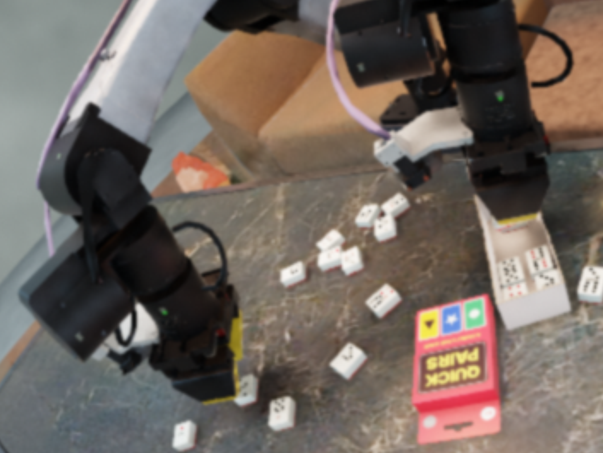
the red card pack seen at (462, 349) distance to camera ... 393 mm
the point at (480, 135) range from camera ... 368 mm
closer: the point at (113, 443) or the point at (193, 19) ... the point at (193, 19)
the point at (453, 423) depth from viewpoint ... 367 mm
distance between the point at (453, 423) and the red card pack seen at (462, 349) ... 61 mm
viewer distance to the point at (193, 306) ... 405 mm
